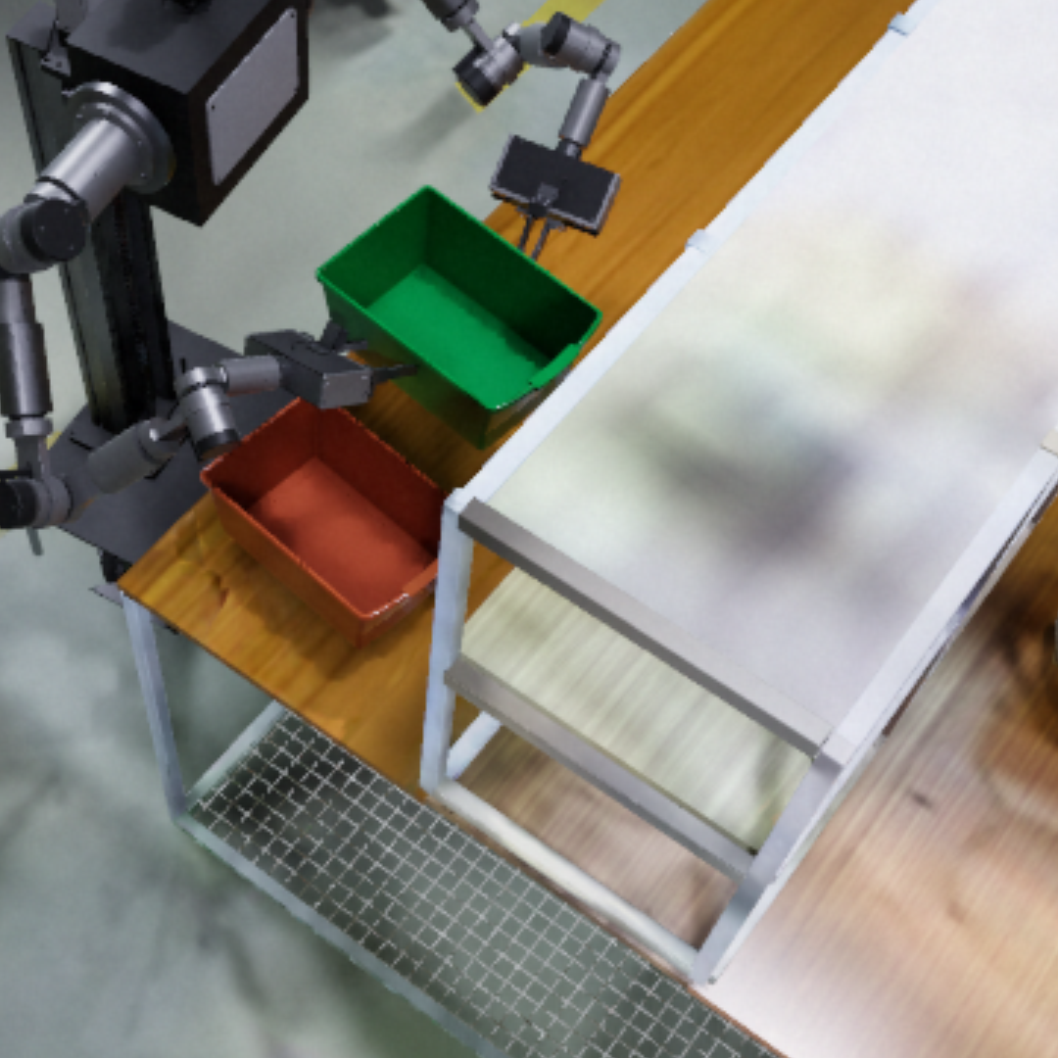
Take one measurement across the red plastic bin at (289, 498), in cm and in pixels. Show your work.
Physical size ≈ 23.8 cm
Edge pixels: (276, 578), (390, 448)
Apparent size = √((390 - 276)² + (578 - 448)²) = 173 px
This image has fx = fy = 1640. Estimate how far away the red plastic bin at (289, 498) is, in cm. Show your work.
Depth = focal length · physical size / apparent size = 1640 · 23.8 / 173 = 225.6 cm
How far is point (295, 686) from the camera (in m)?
2.226
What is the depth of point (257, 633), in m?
2.263
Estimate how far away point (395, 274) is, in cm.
231.0
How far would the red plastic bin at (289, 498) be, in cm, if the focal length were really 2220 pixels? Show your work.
Depth = focal length · physical size / apparent size = 2220 · 23.8 / 173 = 305.4 cm
